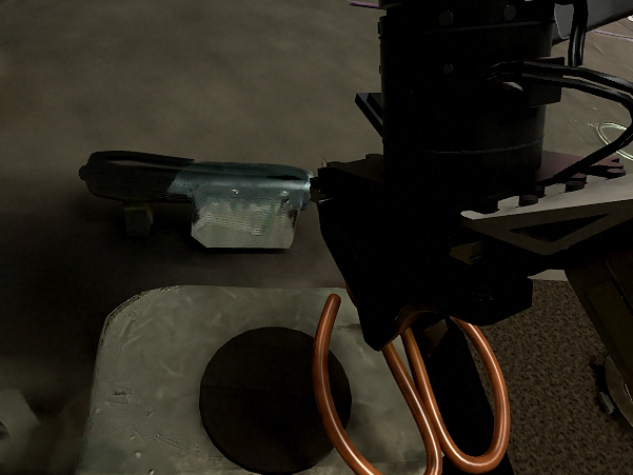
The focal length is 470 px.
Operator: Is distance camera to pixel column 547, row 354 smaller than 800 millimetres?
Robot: yes
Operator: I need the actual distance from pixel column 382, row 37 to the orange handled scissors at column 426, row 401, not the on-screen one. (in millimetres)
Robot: 171
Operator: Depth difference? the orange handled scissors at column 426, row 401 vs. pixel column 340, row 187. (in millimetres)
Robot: 45
